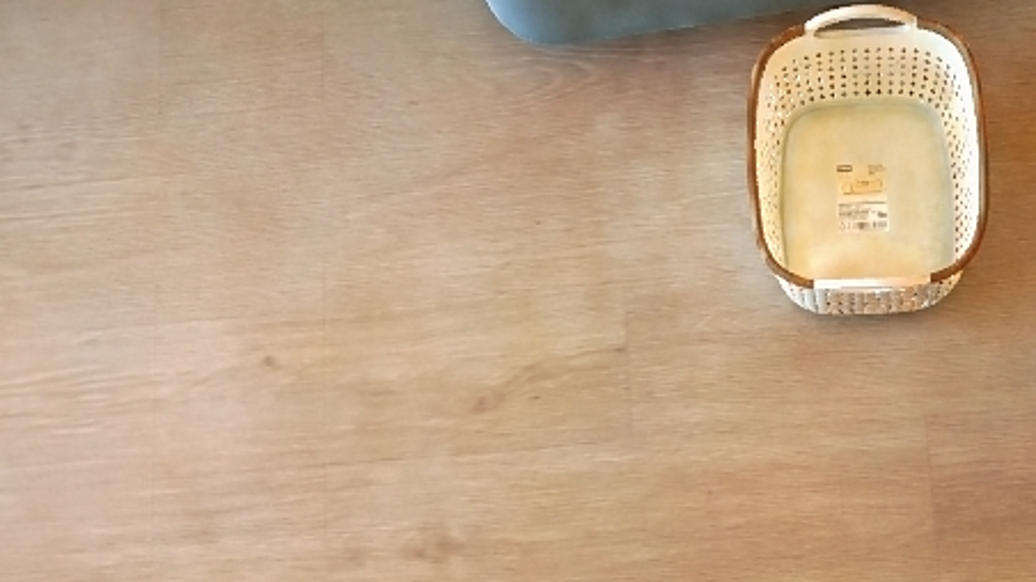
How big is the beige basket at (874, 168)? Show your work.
Physical span ~ 31.3 cm
Edge pixels: (867, 4), (867, 313)
Span in pixels = 313 - 4 = 309 px
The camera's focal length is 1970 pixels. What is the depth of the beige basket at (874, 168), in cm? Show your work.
Depth = focal length * physical span / span in pixels = 1970 * 31.3 / 309 = 199.6 cm
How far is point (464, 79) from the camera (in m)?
2.237
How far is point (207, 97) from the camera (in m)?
2.277
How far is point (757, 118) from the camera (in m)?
2.021
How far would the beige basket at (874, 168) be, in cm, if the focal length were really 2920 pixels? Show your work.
Depth = focal length * physical span / span in pixels = 2920 * 31.3 / 309 = 295.8 cm
